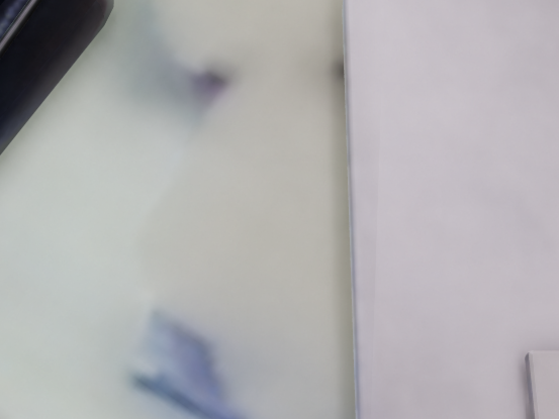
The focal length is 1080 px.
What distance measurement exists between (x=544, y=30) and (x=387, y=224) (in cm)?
7.4

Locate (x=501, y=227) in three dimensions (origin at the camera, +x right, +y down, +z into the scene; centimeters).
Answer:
(5.7, 0.5, 27.6)

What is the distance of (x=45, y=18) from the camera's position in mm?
296

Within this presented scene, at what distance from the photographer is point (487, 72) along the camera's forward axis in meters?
0.294

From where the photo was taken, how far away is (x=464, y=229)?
0.276 metres

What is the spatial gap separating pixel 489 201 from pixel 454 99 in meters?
0.031

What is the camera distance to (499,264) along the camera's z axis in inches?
10.73

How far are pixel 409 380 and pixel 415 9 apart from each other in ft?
0.347

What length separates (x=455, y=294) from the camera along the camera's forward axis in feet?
0.884

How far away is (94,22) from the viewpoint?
0.994 ft

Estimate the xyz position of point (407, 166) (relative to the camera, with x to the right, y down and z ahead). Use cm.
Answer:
(3.4, -1.1, 28.3)

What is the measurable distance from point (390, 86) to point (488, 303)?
6.5cm

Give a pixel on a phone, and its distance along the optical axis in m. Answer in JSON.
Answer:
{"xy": [467, 150], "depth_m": 0.285}

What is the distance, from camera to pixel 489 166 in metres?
0.283

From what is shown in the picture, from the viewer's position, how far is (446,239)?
0.275m
